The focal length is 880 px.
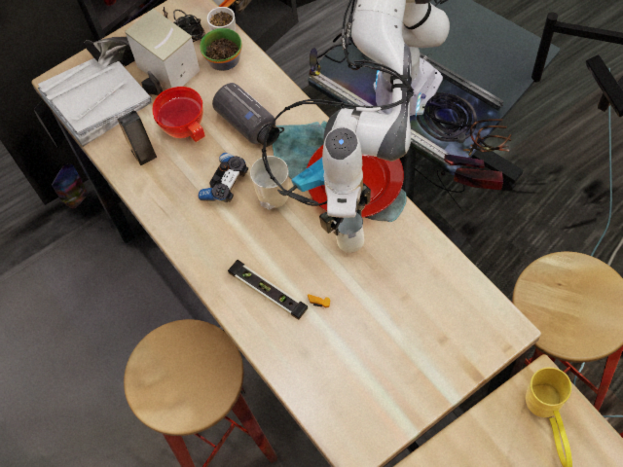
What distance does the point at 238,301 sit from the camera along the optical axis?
2.195 m

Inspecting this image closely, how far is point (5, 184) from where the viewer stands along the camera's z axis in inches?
142.68

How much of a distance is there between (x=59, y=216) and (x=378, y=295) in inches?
70.89

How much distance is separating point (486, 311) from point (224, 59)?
101.9 centimetres

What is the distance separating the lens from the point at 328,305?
2.163m

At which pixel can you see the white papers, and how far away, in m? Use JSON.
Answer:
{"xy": [62, 104], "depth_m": 2.439}

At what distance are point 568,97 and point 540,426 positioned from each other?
6.477 ft

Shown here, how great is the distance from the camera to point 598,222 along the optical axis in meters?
3.324

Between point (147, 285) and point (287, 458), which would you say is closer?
point (287, 458)

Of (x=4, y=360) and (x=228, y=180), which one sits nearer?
(x=228, y=180)

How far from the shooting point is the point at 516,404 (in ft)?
6.649

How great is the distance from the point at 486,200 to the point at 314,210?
129.0 centimetres

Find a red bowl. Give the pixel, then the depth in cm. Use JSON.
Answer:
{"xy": [173, 110], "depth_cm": 244.1}

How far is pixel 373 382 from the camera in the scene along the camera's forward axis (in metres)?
2.072

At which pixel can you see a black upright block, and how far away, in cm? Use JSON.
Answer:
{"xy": [131, 132], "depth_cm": 230.4}

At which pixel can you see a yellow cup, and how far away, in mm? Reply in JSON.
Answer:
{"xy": [544, 382], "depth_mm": 2033}

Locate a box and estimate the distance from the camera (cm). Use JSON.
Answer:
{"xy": [175, 45], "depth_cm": 240.8}

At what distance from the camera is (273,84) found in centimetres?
251.6

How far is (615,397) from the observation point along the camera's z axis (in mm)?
2992

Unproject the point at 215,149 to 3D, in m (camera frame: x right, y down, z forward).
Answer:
(-0.264, -0.232, 2.420)

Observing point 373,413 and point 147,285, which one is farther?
point 147,285

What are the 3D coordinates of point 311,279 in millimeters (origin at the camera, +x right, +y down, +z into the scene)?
(1, 116, 2211)
